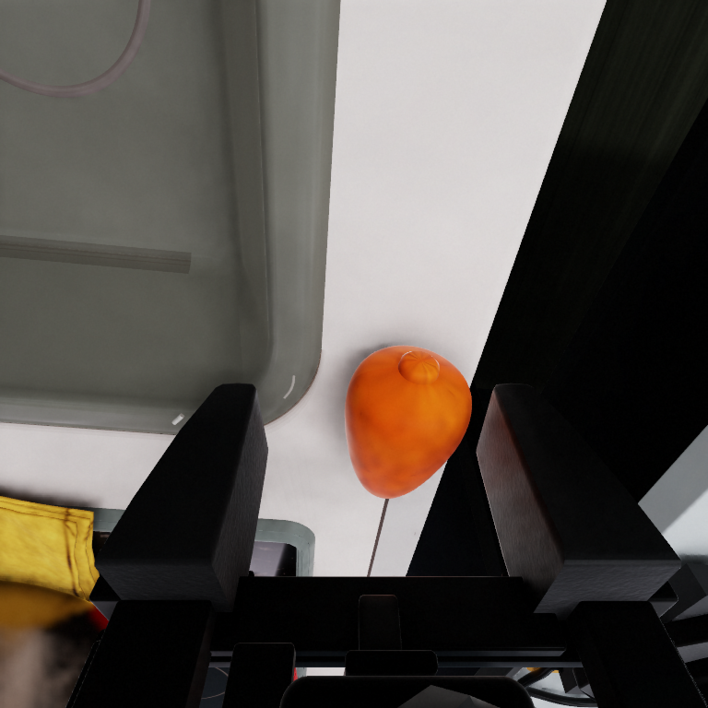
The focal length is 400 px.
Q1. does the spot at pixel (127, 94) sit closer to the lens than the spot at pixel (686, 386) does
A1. yes

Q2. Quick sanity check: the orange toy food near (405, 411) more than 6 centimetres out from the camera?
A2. yes

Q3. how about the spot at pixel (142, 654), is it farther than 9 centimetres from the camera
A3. no

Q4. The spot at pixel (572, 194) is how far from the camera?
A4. 59 centimetres

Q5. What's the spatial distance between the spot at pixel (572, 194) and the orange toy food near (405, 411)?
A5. 63 centimetres

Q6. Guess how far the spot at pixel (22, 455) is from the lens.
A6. 15 centimetres

